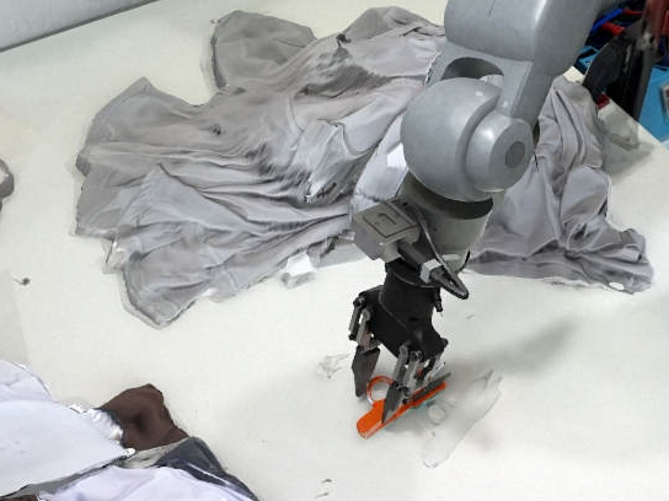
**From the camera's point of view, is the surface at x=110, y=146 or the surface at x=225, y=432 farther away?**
It would be the surface at x=110, y=146.

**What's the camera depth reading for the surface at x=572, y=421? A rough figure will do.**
About 92 centimetres from the camera.

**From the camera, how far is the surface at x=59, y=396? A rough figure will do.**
Depth: 97 centimetres.

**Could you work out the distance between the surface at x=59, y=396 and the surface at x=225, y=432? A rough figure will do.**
Looks like 18 centimetres.

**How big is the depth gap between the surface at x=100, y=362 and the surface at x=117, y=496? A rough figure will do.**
Around 14 centimetres deeper.

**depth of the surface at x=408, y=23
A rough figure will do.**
Roughly 115 centimetres from the viewpoint.

